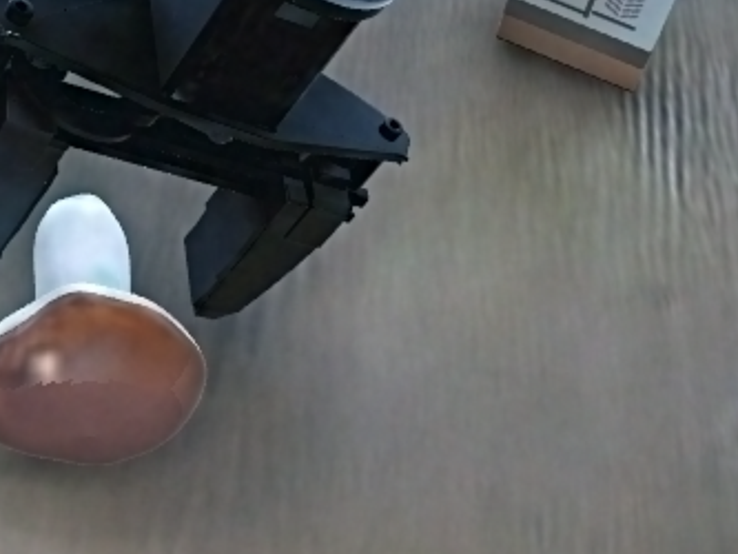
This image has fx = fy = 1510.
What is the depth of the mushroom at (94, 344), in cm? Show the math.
Real span ≈ 4.5 cm
Edges: (24, 308), (199, 398)
Apparent span = sqrt((199 - 24)^2 + (398 - 308)^2) = 197 px
Distance = focal length * real span / apparent span = 1510 * 4.5 / 197 = 34.5 cm
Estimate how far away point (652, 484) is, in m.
0.392
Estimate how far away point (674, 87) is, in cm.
48.2
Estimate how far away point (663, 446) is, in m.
0.400
